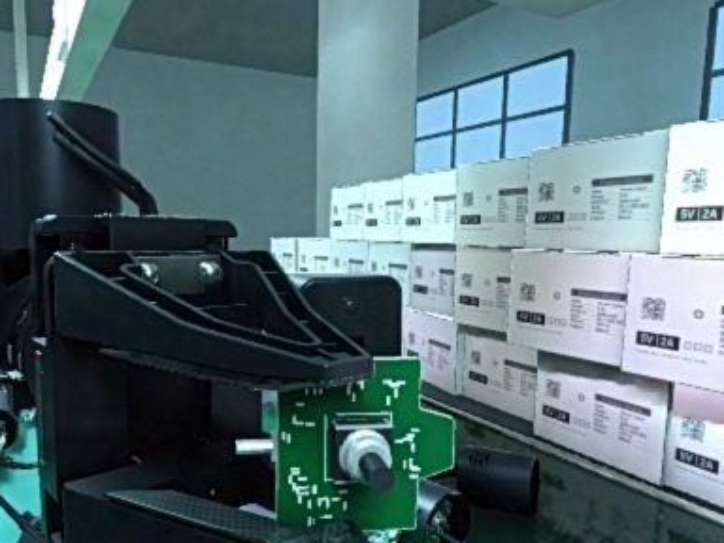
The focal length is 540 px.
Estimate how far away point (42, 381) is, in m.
0.148
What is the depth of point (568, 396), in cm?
64.1
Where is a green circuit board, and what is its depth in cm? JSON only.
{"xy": [376, 445], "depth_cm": 10.5}
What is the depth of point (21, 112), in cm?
20.5
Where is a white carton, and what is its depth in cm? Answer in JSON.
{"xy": [440, 361], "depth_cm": 88.5}
